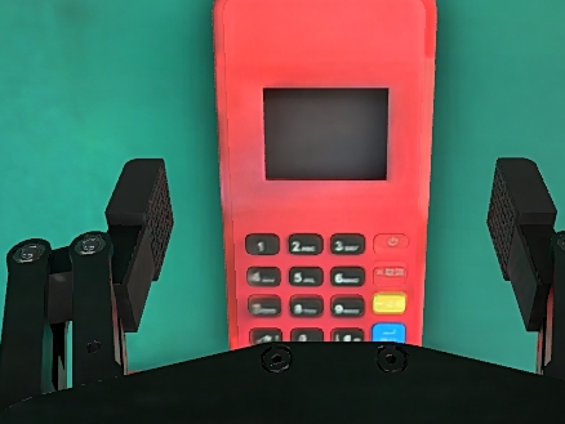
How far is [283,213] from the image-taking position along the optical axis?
0.204m

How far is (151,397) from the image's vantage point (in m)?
0.095

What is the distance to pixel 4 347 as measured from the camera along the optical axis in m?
0.108

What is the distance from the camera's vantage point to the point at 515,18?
0.188 m

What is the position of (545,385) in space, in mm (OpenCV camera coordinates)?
(36, 23, 93)

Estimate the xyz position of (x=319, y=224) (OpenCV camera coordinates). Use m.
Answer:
(0.012, 0.003, 0.205)

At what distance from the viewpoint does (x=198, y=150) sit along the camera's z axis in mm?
212

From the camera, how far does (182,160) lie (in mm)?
214

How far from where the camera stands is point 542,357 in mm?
114

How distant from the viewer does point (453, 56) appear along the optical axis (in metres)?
0.194

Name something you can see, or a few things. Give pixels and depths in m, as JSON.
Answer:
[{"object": "payment terminal", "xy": [329, 107], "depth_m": 0.193}]
